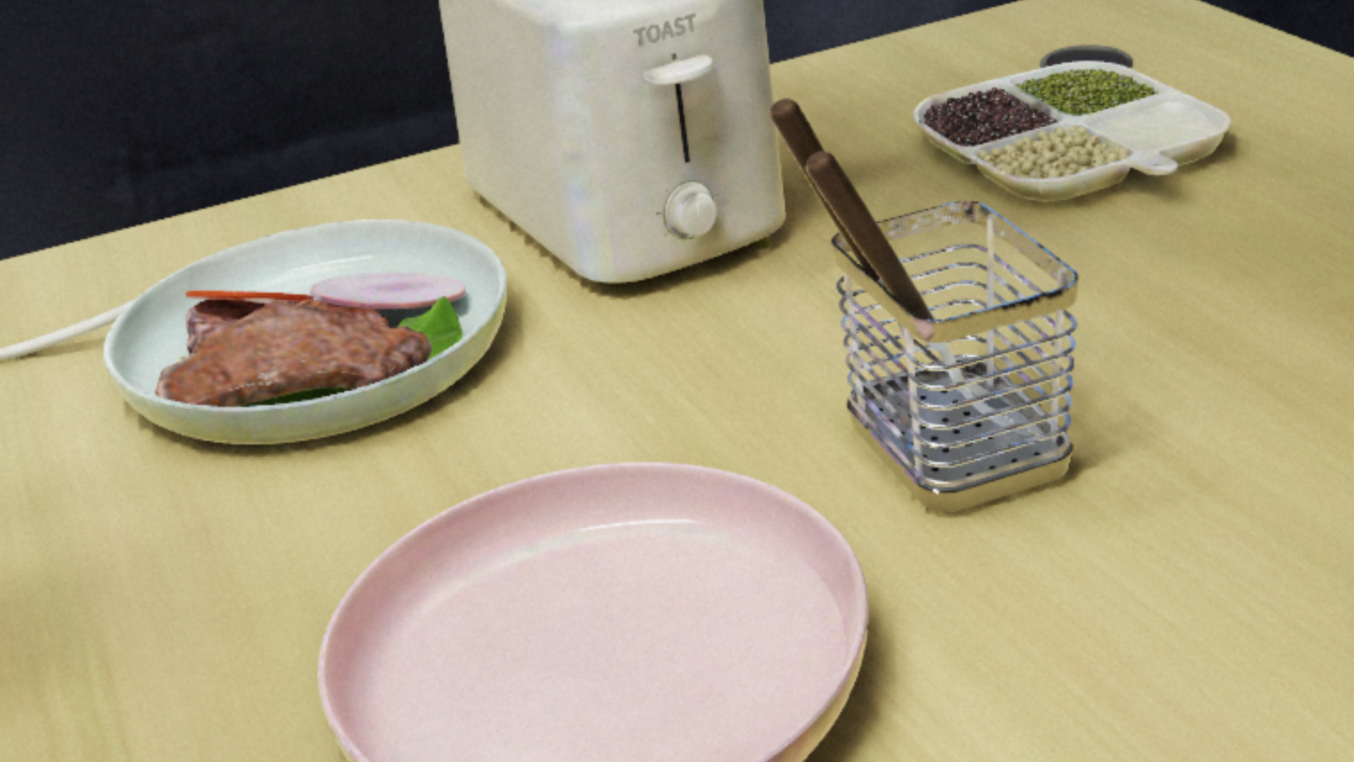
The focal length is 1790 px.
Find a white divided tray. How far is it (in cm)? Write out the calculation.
Pixel: (1007, 120)
Endpoints: (954, 156), (1197, 99)
Apparent size = sqrt((1197 - 954)^2 + (156 - 99)^2) = 250 px
Physical size: about 16.3 cm
Depth = focal length * physical size / apparent size = 1790 * 16.3 / 250 = 116.7 cm
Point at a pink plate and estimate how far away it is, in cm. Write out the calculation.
Pixel: (743, 616)
Endpoints: (324, 715), (868, 606)
Apparent size = sqrt((868 - 324)^2 + (715 - 606)^2) = 555 px
Physical size: about 20.9 cm
Depth = focal length * physical size / apparent size = 1790 * 20.9 / 555 = 67.4 cm
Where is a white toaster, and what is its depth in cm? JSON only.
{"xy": [677, 149], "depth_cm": 96.9}
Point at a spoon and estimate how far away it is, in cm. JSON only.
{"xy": [860, 222], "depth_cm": 72.7}
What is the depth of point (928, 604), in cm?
71.7
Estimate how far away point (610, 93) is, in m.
0.944
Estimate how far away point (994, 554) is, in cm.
74.3
